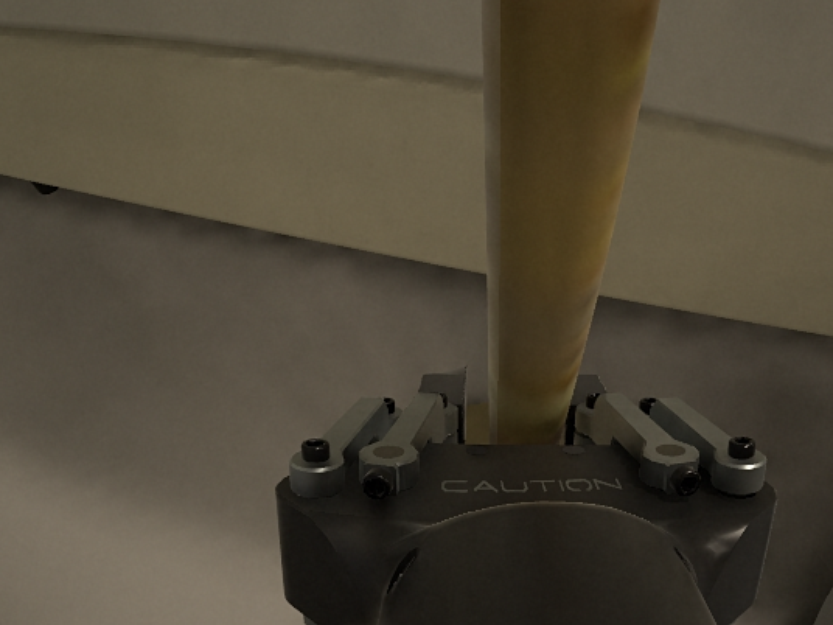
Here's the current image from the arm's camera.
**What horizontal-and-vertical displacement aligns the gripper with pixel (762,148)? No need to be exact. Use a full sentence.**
Pointing the fingers straight at pixel (762,148) calls for a shift of 14 cm to the right and 8 cm up.

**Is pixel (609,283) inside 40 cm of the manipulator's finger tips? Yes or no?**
Yes

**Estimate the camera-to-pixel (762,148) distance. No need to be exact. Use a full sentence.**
In this image, the depth of pixel (762,148) is roughly 34 cm.

